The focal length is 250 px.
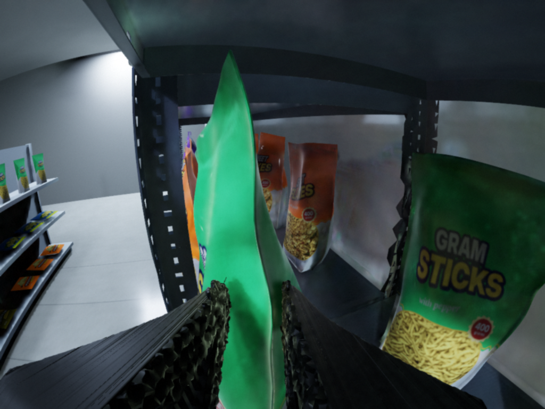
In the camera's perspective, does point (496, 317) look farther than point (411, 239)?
No

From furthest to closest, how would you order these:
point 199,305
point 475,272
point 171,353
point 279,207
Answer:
1. point 279,207
2. point 475,272
3. point 199,305
4. point 171,353

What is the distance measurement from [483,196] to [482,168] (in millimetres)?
25

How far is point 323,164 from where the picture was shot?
1.548 ft

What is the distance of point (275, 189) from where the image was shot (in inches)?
29.64

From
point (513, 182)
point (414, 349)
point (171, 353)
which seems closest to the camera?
point (171, 353)

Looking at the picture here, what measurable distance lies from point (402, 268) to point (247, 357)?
242 millimetres

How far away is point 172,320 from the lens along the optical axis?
0.05 m

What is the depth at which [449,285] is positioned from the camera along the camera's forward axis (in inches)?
7.22

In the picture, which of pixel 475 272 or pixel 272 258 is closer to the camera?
pixel 272 258

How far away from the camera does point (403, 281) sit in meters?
0.25

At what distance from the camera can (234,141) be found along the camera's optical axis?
79mm

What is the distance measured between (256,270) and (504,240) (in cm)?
20.8

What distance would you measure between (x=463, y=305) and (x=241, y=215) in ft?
0.73

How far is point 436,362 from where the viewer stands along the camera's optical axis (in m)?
0.19

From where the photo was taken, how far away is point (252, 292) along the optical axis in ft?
0.29

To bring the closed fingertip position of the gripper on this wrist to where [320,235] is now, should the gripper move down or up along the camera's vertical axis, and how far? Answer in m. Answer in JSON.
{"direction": "down", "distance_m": 0.031}

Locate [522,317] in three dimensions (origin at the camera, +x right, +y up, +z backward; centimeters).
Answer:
(21.9, -9.9, -12.8)

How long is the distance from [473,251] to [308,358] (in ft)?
0.69

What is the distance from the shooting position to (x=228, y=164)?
83 mm

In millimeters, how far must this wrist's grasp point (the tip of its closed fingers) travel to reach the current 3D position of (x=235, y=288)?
9

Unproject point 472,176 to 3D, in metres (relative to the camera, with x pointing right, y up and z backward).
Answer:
(0.181, 0.025, -0.179)

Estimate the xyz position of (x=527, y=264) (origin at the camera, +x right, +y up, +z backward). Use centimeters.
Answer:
(21.2, -5.0, -13.1)

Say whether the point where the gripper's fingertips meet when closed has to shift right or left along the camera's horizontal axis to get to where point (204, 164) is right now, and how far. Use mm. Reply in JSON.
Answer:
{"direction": "left", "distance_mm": 36}

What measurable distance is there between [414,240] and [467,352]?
0.14 metres

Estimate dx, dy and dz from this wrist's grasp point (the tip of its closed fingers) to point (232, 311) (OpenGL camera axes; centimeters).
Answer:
(-1.0, -0.8, -0.5)

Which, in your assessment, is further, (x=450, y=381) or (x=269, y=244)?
(x=450, y=381)
